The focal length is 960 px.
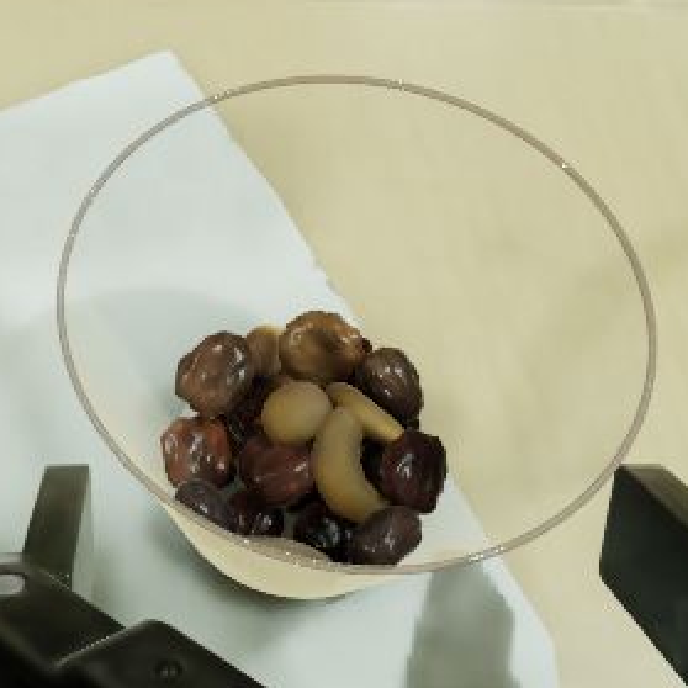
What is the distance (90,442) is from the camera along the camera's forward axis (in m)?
0.20

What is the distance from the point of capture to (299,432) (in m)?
0.19

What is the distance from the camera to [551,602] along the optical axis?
20.0 cm

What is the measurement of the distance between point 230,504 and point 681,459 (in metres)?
0.10

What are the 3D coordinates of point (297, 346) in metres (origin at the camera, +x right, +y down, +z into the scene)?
(-0.010, 0.001, 0.198)

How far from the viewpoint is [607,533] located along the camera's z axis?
0.17 metres

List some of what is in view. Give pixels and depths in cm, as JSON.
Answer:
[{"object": "brown dried fruit", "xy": [223, 358], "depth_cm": 19.0}, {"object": "tan nut", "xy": [287, 417], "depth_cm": 18.5}, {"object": "cashew", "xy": [341, 430], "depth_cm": 18.6}, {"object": "raisin", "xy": [388, 376], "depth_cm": 19.6}]

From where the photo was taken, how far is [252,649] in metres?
0.18

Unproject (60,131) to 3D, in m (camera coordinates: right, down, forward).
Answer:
(-0.072, -0.054, 0.240)

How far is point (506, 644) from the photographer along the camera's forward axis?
0.19 m

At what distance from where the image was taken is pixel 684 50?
294 millimetres

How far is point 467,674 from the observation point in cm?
18.6
